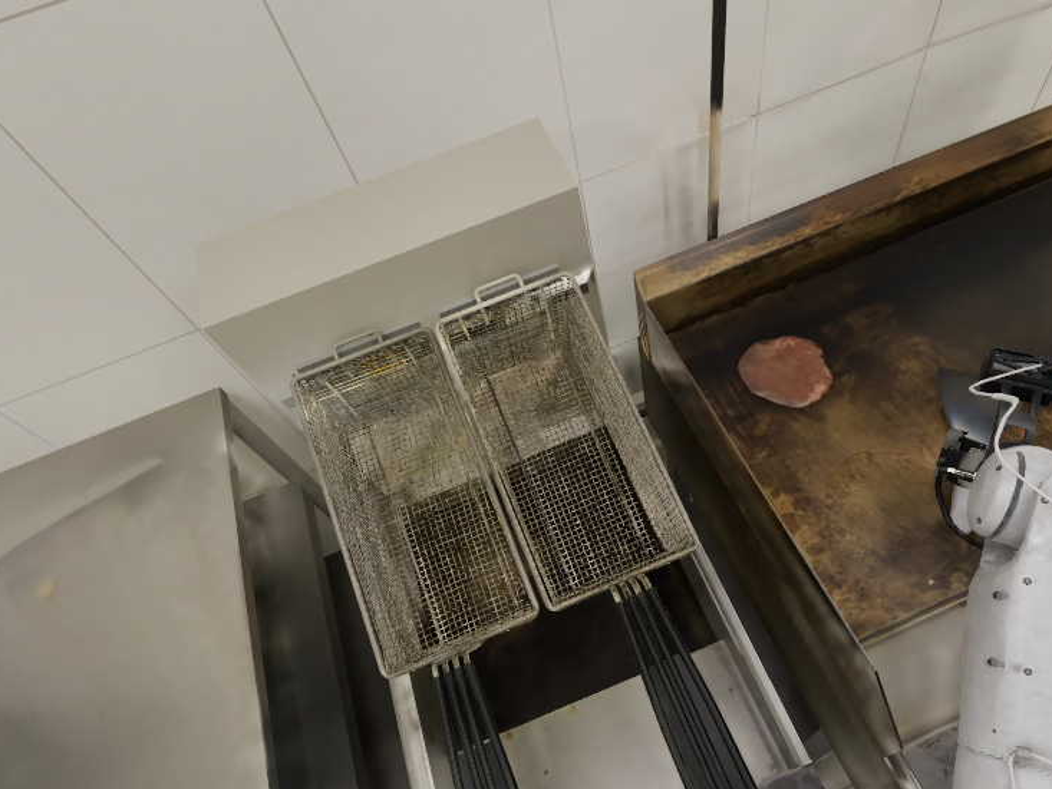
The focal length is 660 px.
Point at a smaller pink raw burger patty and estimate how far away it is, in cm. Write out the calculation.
Location: (794, 370)
Edge pixels: (748, 388), (823, 357)
Size in pixels = sqrt((823 - 748)^2 + (388 - 357)^2) = 81 px
Actual size ≈ 11.7 cm
Distance from the camera = focal length * actual size / size in pixels = 660 * 11.7 / 81 = 95.3 cm
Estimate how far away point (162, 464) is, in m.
1.03
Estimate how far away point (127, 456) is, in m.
1.05
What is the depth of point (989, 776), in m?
0.46
